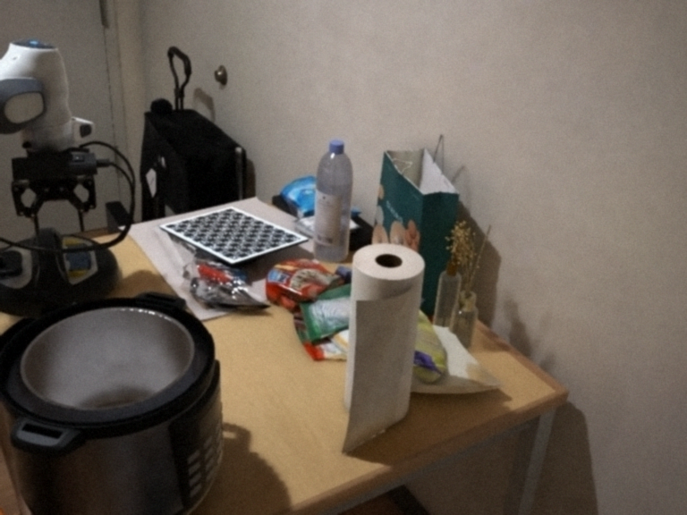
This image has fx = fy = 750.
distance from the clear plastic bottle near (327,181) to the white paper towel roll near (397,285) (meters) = 0.5
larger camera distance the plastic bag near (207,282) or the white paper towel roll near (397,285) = plastic bag
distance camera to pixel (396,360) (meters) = 1.2
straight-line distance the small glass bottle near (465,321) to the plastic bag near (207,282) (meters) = 0.5
